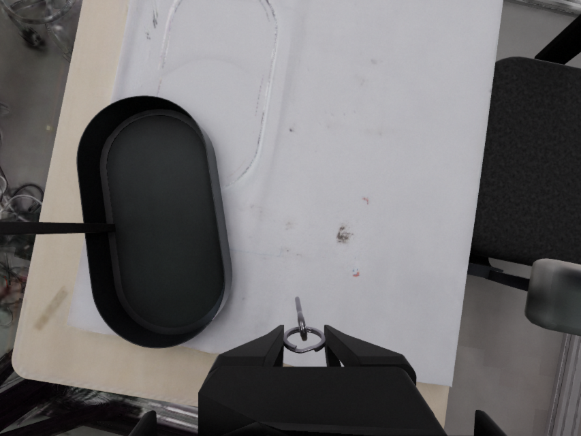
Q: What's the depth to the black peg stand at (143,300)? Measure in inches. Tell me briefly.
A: 11.2 in or so.
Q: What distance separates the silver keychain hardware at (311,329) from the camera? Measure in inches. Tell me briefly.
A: Looks like 6.3 in.
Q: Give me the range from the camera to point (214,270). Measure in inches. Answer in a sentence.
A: It's roughly 11.2 in from the lens.
